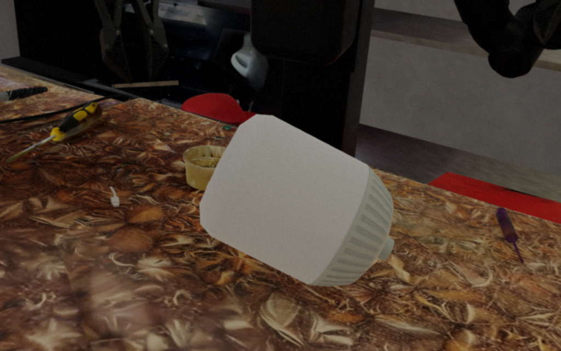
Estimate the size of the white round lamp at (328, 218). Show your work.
Actual size: about 18.4 cm
Edges: (217, 163), (391, 250)
Size in the image = sqrt((391 - 217)^2 + (250 - 163)^2) = 195 px
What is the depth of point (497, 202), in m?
1.53
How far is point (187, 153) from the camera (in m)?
0.77
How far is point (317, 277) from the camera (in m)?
0.54
